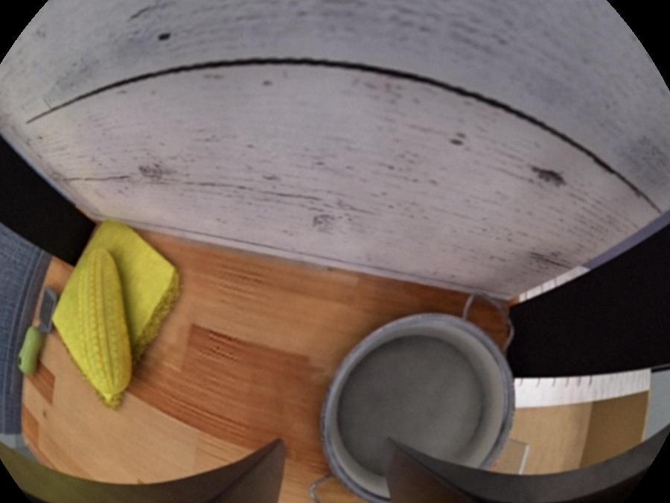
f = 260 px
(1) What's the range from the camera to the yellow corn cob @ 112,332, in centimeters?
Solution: 10.4 cm
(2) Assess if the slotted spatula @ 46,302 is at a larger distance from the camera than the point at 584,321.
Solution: Yep
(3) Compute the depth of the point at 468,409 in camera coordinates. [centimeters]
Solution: 12.0 cm
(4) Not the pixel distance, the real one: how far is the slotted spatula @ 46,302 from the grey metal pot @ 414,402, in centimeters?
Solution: 29.9 cm
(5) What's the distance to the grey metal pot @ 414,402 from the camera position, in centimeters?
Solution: 12.2 cm
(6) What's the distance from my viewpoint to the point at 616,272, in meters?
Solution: 0.063 m
